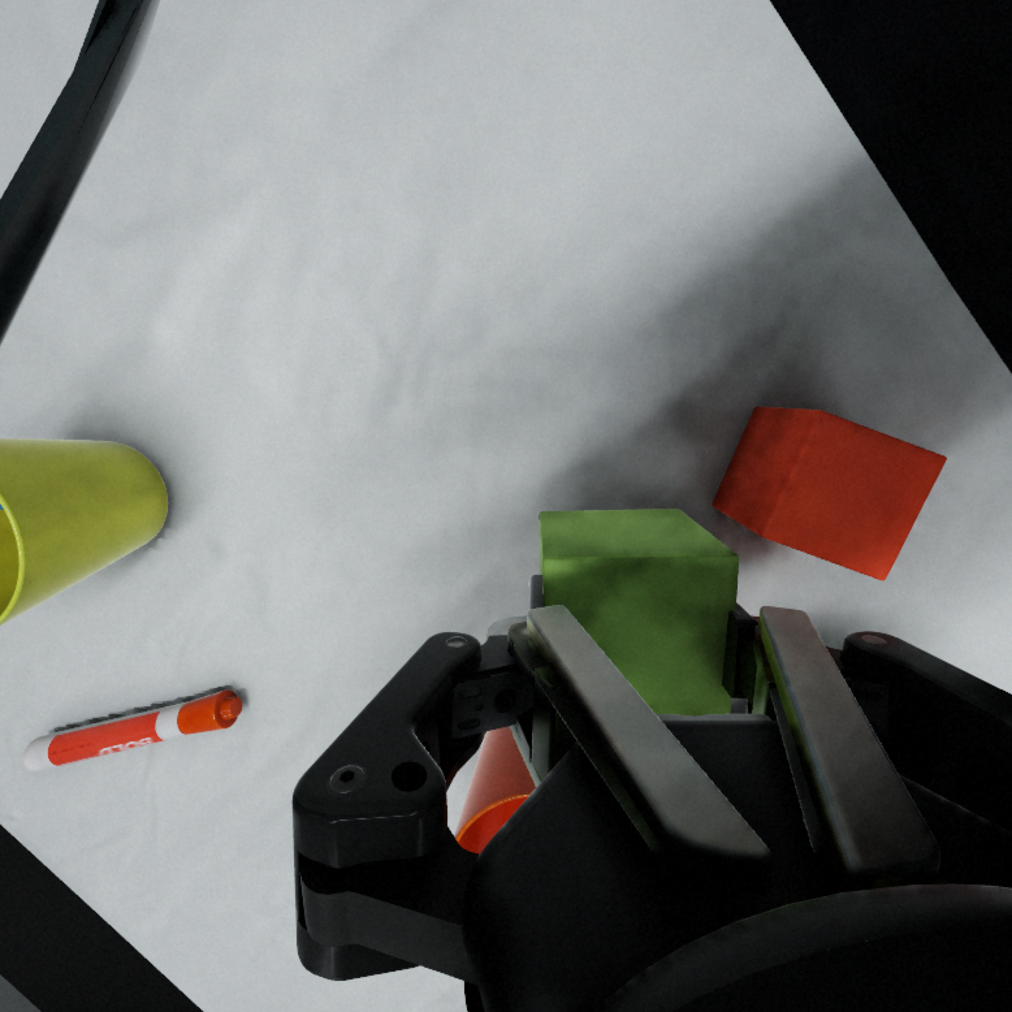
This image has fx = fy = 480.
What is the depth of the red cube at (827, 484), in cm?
18.3
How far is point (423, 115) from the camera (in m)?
0.216
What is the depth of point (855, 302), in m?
0.223
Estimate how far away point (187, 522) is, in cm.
25.2
